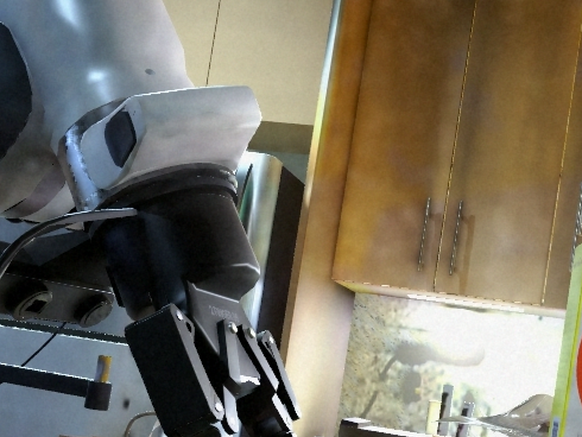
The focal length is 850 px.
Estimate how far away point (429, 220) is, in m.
2.343
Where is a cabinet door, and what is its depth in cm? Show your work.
Pixel: (511, 213)
Endpoints: (457, 136), (562, 151)
Apparent span = sqrt((562 - 457)^2 + (151 - 136)^2) = 106 px
Physical span: about 29.0 cm
Distance = focal length * physical span / apparent span = 850 * 29.0 / 106 = 232.5 cm
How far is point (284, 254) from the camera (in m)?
2.243
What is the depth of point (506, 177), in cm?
231.0
